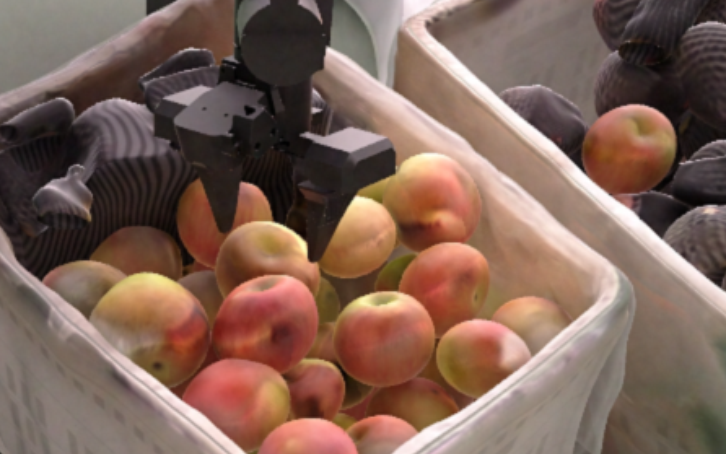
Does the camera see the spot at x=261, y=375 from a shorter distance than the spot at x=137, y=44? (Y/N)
Y
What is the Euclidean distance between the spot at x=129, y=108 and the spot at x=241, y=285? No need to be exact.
0.2 m
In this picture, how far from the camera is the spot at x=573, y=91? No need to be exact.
1.9 m
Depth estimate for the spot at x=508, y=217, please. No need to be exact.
1.5 m
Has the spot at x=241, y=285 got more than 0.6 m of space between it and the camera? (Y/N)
Y
